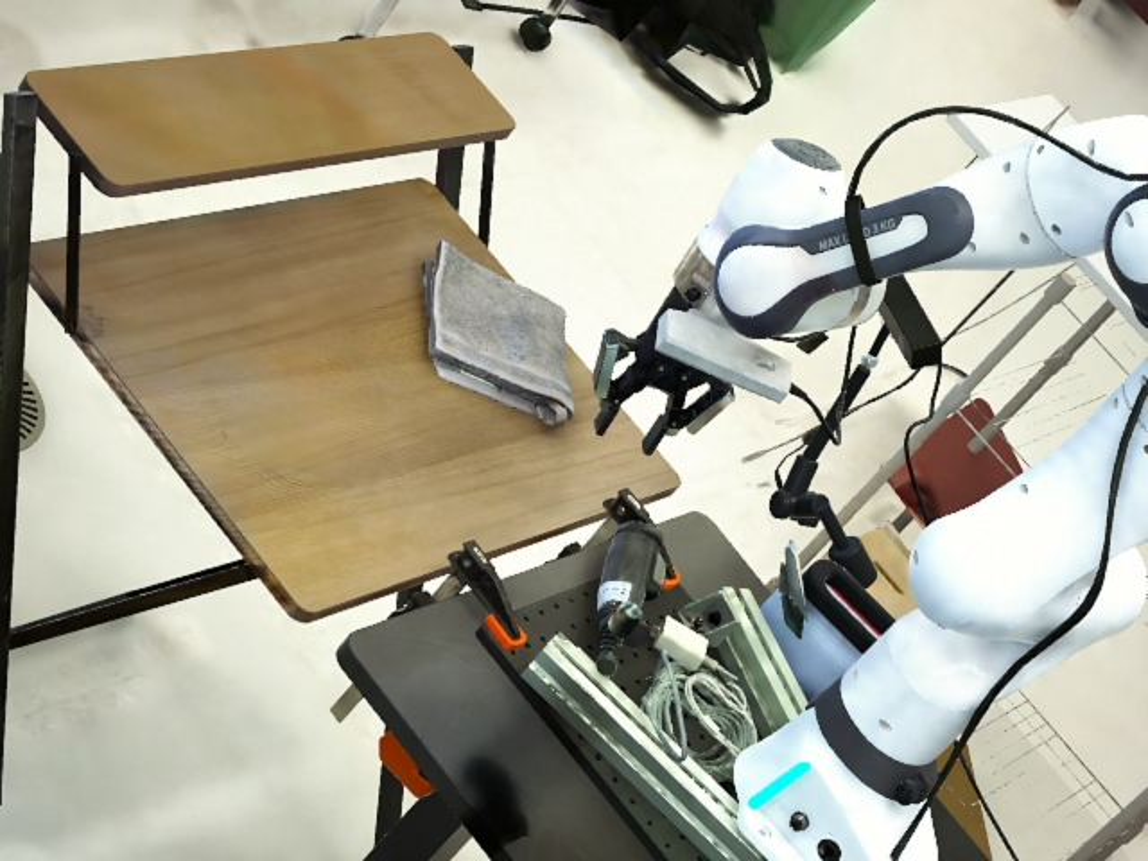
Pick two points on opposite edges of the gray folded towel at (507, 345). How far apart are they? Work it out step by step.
True size: about 17.1 cm
Edge pixels: (425, 299), (570, 380)
Size in pixels = sqrt((570 - 425)^2 + (380 - 299)^2) = 166 px
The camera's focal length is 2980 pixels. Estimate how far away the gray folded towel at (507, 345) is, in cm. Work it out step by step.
Distance = focal length * true size / size in pixels = 2980 * 17.1 / 166 = 307.0 cm
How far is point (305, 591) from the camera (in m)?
2.63
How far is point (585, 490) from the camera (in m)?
3.00
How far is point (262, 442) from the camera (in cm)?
274.4
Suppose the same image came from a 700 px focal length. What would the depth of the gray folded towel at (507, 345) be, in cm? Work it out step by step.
Distance = focal length * true size / size in pixels = 700 * 17.1 / 166 = 72.1 cm
